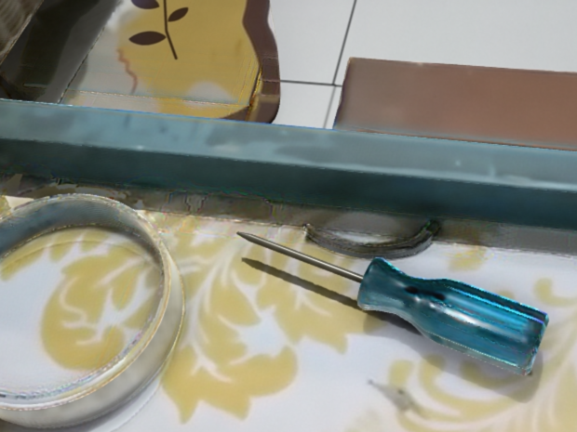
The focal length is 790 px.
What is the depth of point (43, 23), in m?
1.01
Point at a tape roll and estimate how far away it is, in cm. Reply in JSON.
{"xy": [21, 219], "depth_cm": 28.4}
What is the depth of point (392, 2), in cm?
100.9
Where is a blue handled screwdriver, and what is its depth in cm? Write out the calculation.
Pixel: (461, 330)
Opposite edges: (242, 232), (539, 346)
Apparent size = √((539 - 242)² + (346 - 232)²) = 318 px
Real size ≈ 10.8 cm
Distance from the camera = focal length · real size / apparent size = 790 · 10.8 / 318 = 26.8 cm
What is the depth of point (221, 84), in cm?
94.8
